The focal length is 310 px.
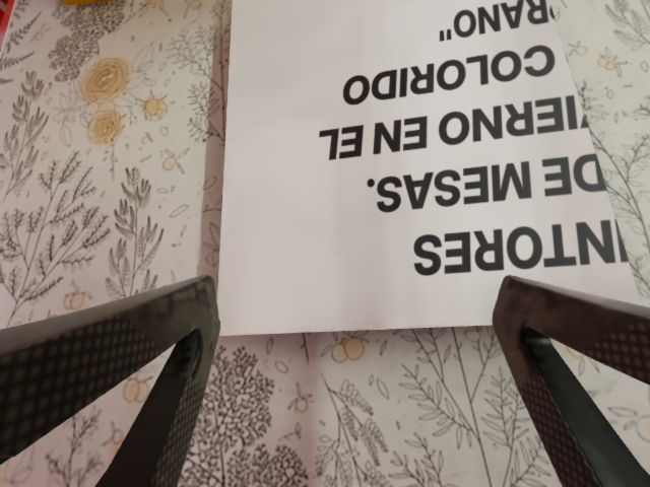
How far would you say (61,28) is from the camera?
0.249 metres

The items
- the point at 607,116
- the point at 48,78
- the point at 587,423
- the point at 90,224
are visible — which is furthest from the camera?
the point at 48,78

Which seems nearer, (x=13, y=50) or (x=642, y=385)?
(x=642, y=385)

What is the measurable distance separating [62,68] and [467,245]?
314mm

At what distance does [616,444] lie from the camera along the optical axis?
0.168 feet

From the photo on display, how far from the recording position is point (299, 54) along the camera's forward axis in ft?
0.502

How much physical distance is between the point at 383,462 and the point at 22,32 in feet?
1.334

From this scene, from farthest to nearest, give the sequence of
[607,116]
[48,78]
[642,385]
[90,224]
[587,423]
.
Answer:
[48,78]
[90,224]
[607,116]
[642,385]
[587,423]

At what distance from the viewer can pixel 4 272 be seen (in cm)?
19.7

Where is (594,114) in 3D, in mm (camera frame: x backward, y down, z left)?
(-158, -67, -139)

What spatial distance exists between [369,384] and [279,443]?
0.166ft

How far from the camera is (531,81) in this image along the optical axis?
128mm

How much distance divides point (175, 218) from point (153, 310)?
0.155 meters

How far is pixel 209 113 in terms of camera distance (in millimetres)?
202

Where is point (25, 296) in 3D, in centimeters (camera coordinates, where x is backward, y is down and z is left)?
(-19.0, 3.3, 18.4)

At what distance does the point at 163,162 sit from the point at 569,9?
25.8 centimetres

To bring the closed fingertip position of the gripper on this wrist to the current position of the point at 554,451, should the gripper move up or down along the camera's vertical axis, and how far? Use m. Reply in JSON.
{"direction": "down", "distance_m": 0.024}

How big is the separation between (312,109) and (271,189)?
4.3cm

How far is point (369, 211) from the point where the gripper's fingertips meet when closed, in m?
0.059

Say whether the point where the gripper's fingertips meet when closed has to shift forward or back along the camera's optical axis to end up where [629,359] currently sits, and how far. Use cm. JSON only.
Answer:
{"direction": "back", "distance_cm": 3.2}

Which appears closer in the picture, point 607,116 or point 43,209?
point 607,116

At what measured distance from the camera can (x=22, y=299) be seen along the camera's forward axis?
0.190m

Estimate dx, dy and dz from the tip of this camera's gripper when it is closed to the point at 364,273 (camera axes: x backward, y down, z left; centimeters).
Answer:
(-4.6, -0.2, -0.8)

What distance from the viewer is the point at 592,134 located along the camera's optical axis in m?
0.156

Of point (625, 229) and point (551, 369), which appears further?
point (625, 229)

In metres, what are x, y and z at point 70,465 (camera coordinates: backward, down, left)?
(-0.159, 0.114, 0.131)

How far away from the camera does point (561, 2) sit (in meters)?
0.178
